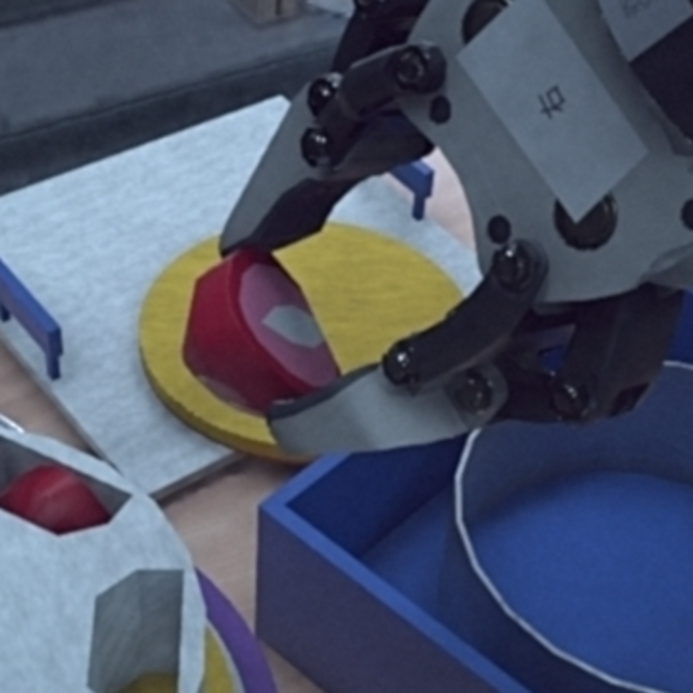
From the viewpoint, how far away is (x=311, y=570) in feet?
1.536

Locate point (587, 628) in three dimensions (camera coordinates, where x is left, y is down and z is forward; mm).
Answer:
(-86, 101, 524)

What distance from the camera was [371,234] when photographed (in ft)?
2.157

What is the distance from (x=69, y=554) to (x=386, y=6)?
0.520ft

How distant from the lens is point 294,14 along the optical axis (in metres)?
1.983

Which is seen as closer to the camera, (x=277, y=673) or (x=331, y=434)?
(x=331, y=434)

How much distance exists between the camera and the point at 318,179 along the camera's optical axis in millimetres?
310

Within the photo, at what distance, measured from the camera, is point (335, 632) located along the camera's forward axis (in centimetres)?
47.7

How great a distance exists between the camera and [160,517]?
0.374 m

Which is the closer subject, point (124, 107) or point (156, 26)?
point (124, 107)

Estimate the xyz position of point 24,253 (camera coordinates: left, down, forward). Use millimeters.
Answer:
(142, -41, 649)

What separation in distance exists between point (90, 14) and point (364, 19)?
5.651 feet

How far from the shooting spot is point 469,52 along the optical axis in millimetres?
271

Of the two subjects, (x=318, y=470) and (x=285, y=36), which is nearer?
(x=318, y=470)

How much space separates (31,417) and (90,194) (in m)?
0.135

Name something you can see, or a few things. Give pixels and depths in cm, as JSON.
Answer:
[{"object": "strawberry", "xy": [239, 349], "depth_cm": 30.6}]

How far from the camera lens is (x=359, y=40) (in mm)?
305

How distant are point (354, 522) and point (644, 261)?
282 mm
